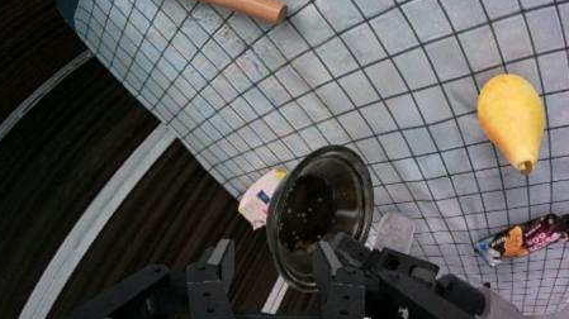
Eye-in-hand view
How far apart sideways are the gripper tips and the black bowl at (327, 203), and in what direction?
5.6 cm right.

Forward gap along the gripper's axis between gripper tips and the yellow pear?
2.0 cm.

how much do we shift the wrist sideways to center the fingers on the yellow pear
20.7 cm right.

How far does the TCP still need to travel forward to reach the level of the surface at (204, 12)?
19.2 cm.

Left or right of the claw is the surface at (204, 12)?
Left.

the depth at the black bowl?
27.8 cm.

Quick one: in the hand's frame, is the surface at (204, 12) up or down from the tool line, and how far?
24.6 cm up.

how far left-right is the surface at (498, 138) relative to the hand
20.0 cm right.

